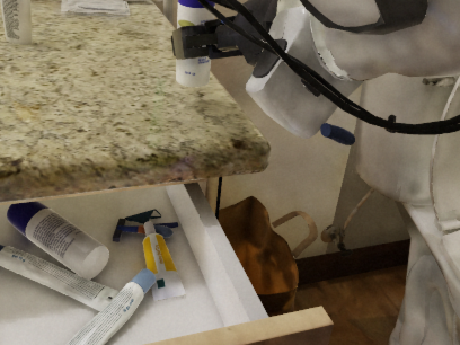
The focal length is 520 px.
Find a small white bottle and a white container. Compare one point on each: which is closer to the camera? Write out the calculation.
Small white bottle: at (12, 26), depth: about 67.9 cm
White container: at (86, 249), depth: about 48.9 cm
Comparison: 48.9 < 67.9
Closer: white container
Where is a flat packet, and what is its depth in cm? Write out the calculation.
Pixel: (109, 6)
Edge pixels: (62, 3), (128, 7)
Span in pixels = sqrt((128 - 62)^2 + (7 - 3)^2) = 66 px
Real span: about 10.8 cm
Depth = focal length * real span / span in pixels = 520 * 10.8 / 66 = 85.1 cm
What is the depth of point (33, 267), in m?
0.488
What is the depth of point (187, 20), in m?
0.516
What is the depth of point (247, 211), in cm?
120.6
